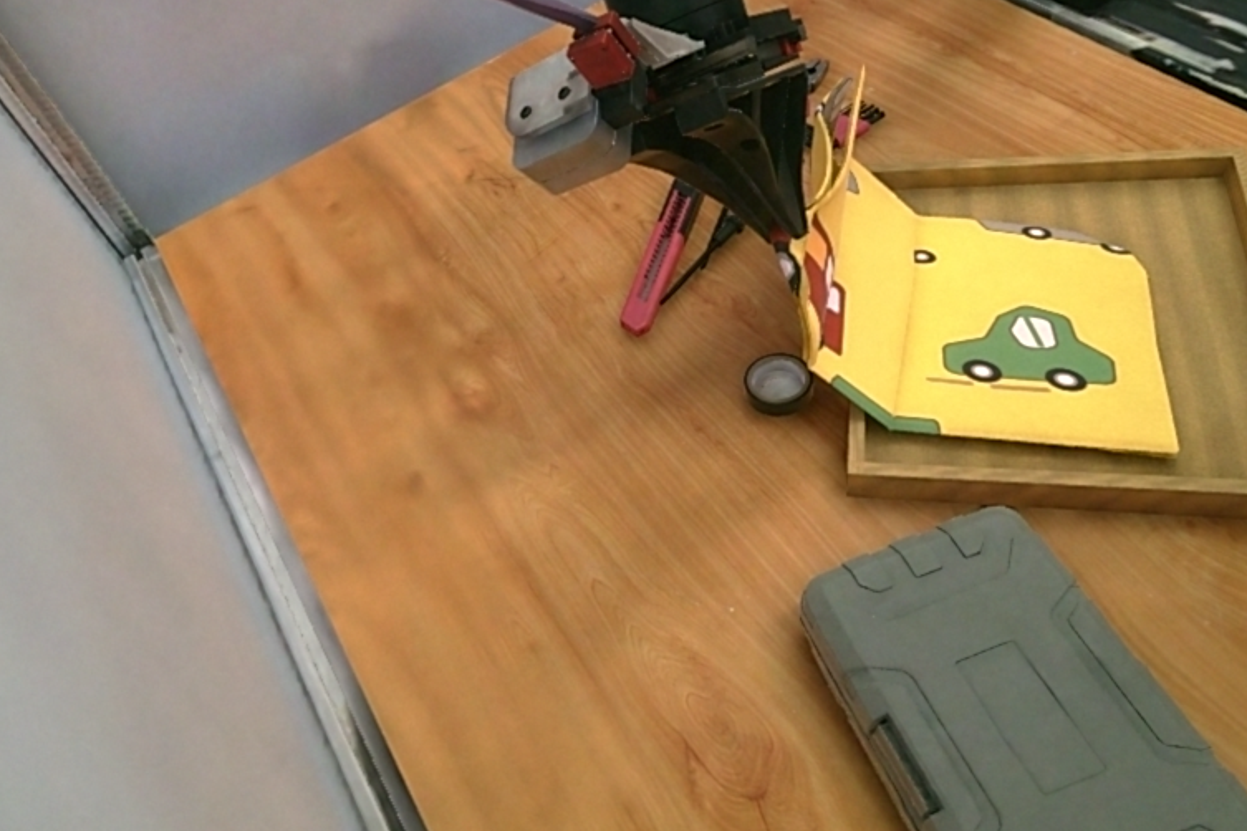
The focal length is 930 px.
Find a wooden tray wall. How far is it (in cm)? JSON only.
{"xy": [934, 477], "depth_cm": 50.4}
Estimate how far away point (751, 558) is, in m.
0.53
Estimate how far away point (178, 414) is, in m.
0.72
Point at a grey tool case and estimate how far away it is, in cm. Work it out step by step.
Location: (1032, 811)
Endpoints: (909, 829), (1164, 688)
Apparent size = √((1164 - 909)² + (829 - 688)²) = 291 px
True size ≈ 12.4 cm
Depth = focal length · true size / apparent size = 930 · 12.4 / 291 = 39.6 cm
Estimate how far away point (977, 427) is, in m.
0.52
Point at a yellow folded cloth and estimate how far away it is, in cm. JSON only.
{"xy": [969, 315], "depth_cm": 56.1}
